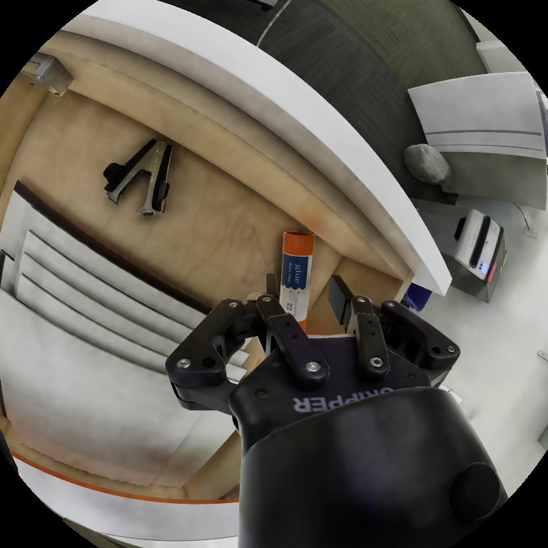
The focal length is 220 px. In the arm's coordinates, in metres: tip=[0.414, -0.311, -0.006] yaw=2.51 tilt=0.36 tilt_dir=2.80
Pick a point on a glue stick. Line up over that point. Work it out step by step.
Glue stick: pixel (300, 290)
Going straight down, the gripper lands at: (292, 276)
Offset right in the picture: about 0.007 m
Offset up in the picture: about -0.012 m
Picture right, in the arm's axes = (cos(yaw), sin(yaw)) = (cos(2.51), sin(2.51)) = (-0.807, 0.590)
Picture up, in the arm's axes = (-sin(yaw), cos(yaw)) = (-0.590, -0.807)
Move = offset right * picture right + offset up * picture up = 0.007 * (-0.807, 0.590) + (-0.012) * (-0.590, -0.807) = (0.001, 0.014) m
Goal = tip + move = (0.414, -0.311) + (0.001, 0.014) = (0.415, -0.297) m
Length of the move = sqrt(0.001^2 + 0.014^2) = 0.014 m
Lined up before moving (within 0.02 m)? 0.014 < 0.02, so yes
